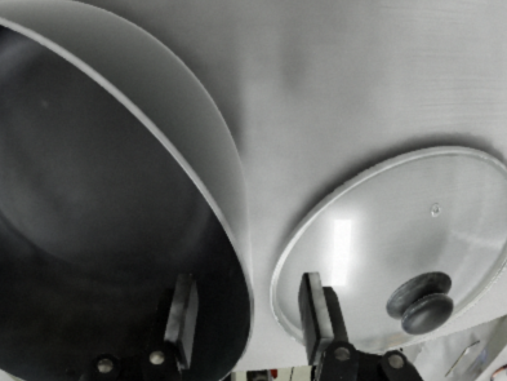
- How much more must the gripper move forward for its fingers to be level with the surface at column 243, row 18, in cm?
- About 7.7 centimetres.
